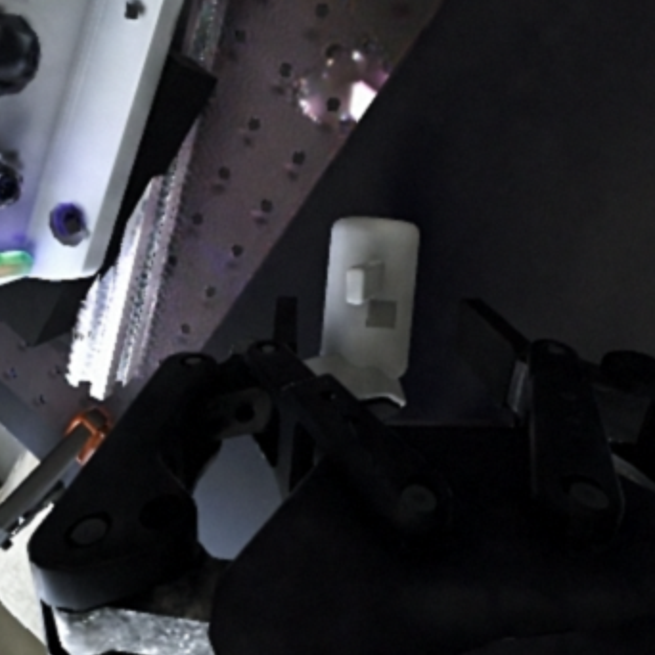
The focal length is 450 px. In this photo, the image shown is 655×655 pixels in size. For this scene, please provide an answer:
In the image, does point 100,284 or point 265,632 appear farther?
point 100,284

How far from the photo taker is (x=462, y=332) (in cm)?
16.4

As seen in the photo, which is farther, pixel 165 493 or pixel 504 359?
pixel 504 359

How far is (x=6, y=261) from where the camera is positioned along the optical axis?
15.7 cm

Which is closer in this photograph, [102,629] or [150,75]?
[102,629]

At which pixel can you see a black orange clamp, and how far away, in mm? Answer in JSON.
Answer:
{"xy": [14, 514], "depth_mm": 259}

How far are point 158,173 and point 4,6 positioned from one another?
0.076m

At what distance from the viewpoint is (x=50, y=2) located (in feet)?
0.377

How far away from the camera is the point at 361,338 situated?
16.6 cm

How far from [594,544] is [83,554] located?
0.073 meters

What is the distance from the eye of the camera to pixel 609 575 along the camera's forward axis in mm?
70

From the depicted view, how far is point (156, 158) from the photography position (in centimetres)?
16.7

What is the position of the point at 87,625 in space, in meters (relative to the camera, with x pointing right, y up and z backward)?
(-0.034, -0.041, -0.068)

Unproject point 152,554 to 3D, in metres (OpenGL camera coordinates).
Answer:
(-0.025, -0.031, -0.066)

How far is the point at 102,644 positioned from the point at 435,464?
0.059 metres

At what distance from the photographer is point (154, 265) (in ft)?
0.683

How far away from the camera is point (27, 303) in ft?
0.619

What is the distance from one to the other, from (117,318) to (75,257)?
1.79 inches
